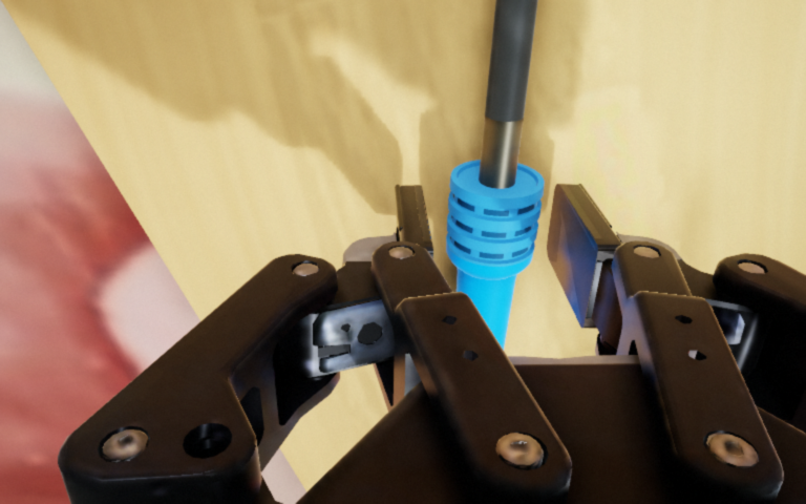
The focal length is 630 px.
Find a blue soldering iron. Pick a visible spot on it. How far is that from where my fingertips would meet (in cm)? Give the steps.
Where the fingertips would meet: pixel (485, 217), depth ≈ 17.1 cm
Blue soldering iron: pixel (479, 221), depth ≈ 15.6 cm
Forward = object depth - fingertip depth = 15.6 - 17.1 = -1.5 cm
Right of the fingertips ≈ -0.3 cm
Down from the fingertips ≈ 0.2 cm
Straight-line distance = √(forward² + right² + down²) = √((-1.5)² + (-0.3)² + 0.2²) = 1.5 cm
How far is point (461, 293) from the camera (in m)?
0.103
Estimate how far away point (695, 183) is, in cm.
17.8
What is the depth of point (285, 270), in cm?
11.7
